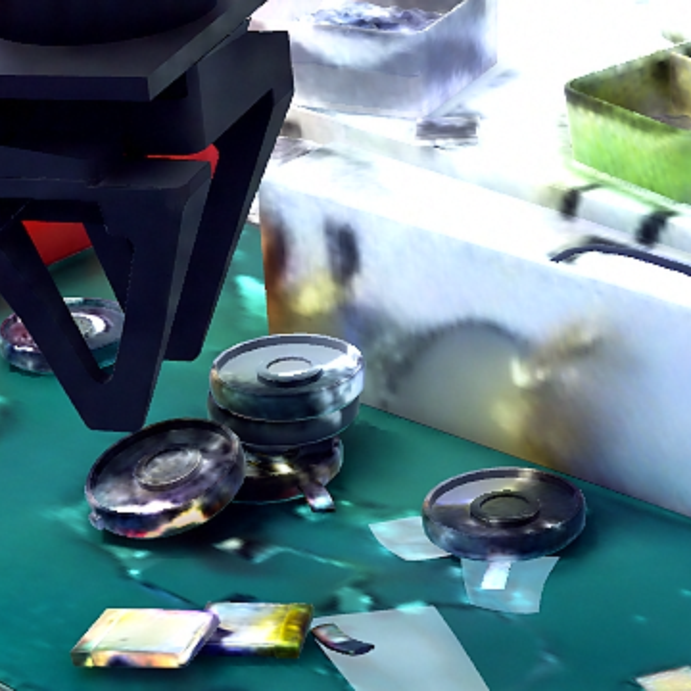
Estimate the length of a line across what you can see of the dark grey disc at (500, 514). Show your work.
Physical size ≈ 4.5 cm
Endpoints: (420, 514), (585, 514)
Size in the image = 585 - 420 = 165 px
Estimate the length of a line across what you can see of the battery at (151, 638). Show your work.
Physical size ≈ 3.4 cm
Endpoints: (82, 637), (207, 640)
Size in the image = √((207 - 82)² + (640 - 637)²) = 125 px
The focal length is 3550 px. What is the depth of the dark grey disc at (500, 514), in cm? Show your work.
Depth = focal length · physical size / size in the image = 3550 · 4.5 / 165 = 96.8 cm
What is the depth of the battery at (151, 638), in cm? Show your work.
Depth = focal length · physical size / size in the image = 3550 · 3.4 / 125 = 96.6 cm
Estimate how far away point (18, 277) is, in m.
0.861
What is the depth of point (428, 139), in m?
1.044
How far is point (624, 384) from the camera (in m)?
0.976
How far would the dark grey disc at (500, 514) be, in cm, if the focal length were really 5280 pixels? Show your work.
Depth = focal length · physical size / size in the image = 5280 · 4.5 / 165 = 144.0 cm
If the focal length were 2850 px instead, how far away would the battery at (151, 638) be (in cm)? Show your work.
Depth = focal length · physical size / size in the image = 2850 · 3.4 / 125 = 77.5 cm
